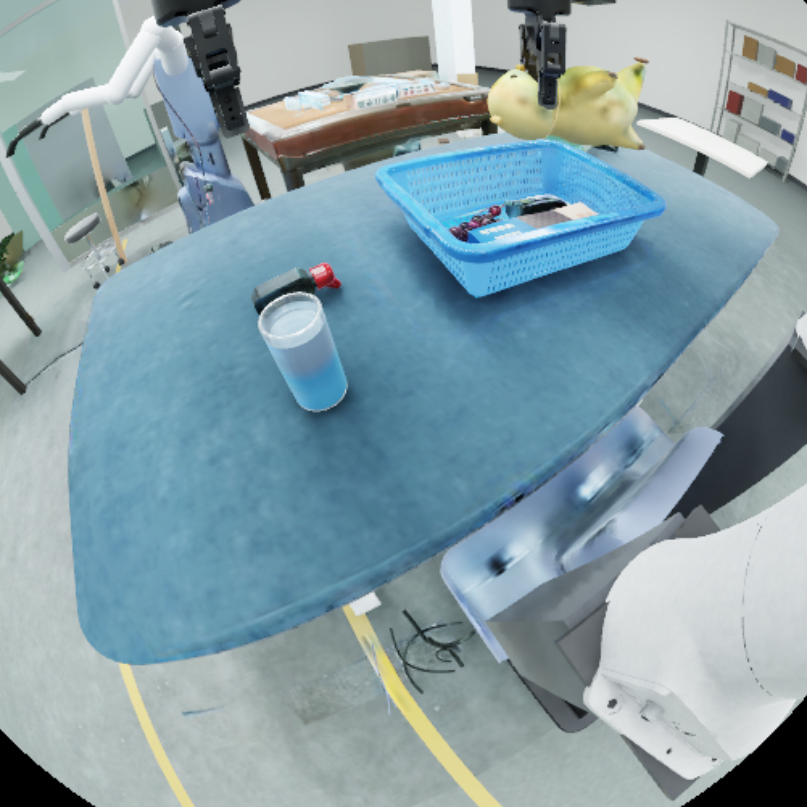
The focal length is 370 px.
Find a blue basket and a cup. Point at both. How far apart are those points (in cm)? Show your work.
Blue basket: pixel (564, 252), depth ≈ 40.3 cm
Cup: pixel (293, 316), depth ≈ 32.3 cm
Offset across the image ≈ 30.6 cm
Depth offset = 40.3 - 32.3 = 8.0 cm
Distance = √(offset across the image² + depth offset²) = √(30.6² + 8.0²) = 31.6 cm
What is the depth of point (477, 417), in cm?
32.7
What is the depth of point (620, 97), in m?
0.306
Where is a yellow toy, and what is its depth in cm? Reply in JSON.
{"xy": [590, 113], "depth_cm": 32.3}
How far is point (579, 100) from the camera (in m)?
0.319
